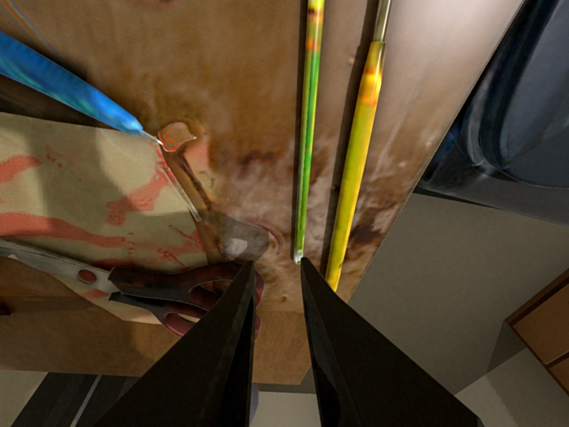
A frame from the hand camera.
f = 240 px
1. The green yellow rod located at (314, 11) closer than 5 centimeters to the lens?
no
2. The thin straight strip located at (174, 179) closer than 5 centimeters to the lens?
no
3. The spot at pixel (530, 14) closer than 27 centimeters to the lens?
yes
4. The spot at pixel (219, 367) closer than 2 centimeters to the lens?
no
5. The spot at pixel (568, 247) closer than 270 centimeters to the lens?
yes
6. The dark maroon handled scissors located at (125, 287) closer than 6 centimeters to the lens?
no
